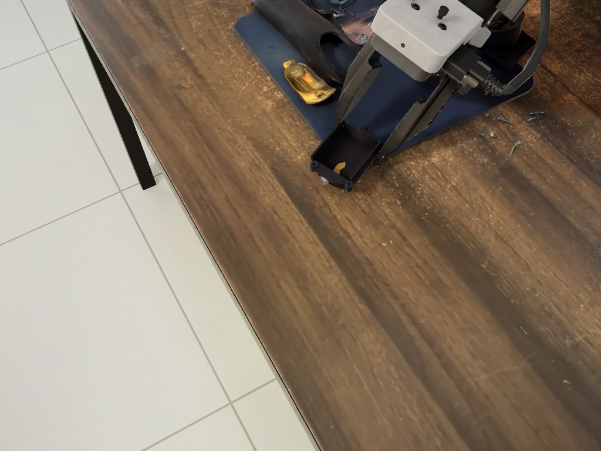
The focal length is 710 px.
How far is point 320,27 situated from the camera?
1.995 ft

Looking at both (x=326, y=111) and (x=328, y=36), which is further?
(x=328, y=36)

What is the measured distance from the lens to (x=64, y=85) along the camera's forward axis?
70.83 inches

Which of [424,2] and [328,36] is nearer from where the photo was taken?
[424,2]

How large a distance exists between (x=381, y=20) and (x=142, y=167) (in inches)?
45.88

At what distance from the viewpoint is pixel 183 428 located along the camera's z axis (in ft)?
4.026

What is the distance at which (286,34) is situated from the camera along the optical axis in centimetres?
62.8

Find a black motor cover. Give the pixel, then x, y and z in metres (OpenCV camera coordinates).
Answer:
[345,150], at (0.034, -0.057, 0.533)

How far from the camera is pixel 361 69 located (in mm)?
497

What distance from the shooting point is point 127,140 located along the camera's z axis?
1442mm

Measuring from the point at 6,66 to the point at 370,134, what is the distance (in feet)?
5.279

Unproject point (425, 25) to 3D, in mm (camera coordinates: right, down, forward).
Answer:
(73, -117, 415)

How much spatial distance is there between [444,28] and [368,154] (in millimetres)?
131

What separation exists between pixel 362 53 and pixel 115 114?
0.976 meters

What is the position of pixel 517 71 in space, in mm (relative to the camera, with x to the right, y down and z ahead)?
(180, -127, 589)

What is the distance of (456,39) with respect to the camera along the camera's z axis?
417 mm

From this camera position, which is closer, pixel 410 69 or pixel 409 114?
pixel 410 69

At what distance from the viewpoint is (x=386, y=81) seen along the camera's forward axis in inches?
23.39
